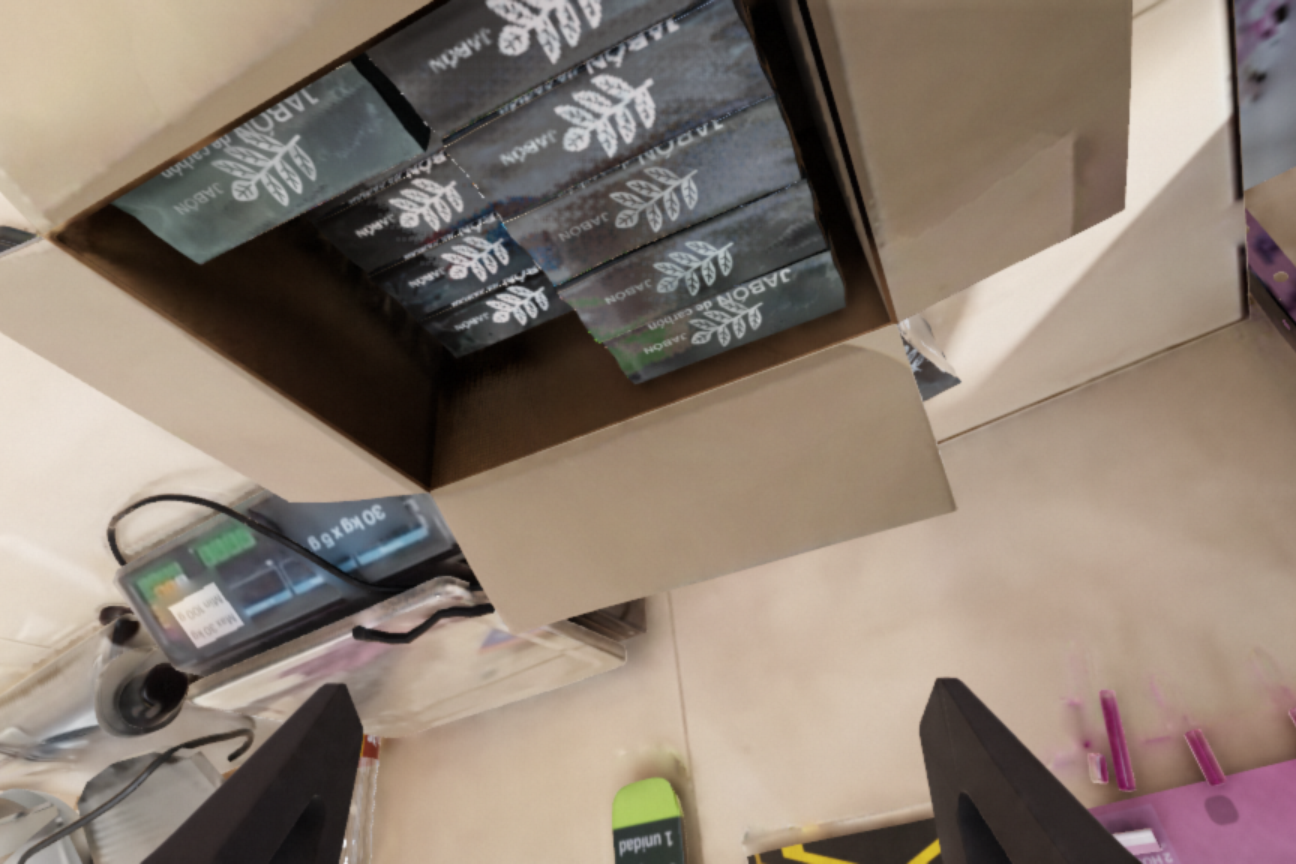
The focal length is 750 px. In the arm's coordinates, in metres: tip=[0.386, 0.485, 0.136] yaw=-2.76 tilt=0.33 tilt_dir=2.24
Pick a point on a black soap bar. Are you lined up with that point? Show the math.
Black soap bar: at (401, 221)
Going straight down, the gripper lands at: (584, 70)
Error right in the image ≈ -0.086 m
Error up in the image ≈ -0.100 m
Image right, in the arm's axes = (cos(yaw), sin(yaw)) = (cos(-2.76), sin(-2.76)) = (-0.928, -0.372)
Image up, in the arm's axes = (-sin(yaw), cos(yaw)) = (0.372, -0.928)
Move = error right · image right + error up · image up = -0.086 · (-0.928, -0.372) + (-0.100) · (0.372, -0.928) = (0.043, 0.125) m
Goal = tip + move = (0.386, 0.485) + (0.043, 0.125) = (0.429, 0.610) m
Distance to move = √(0.043² + 0.125²) = 0.132 m
Lined up (within 0.02 m)? 0.132 ≥ 0.02, so no
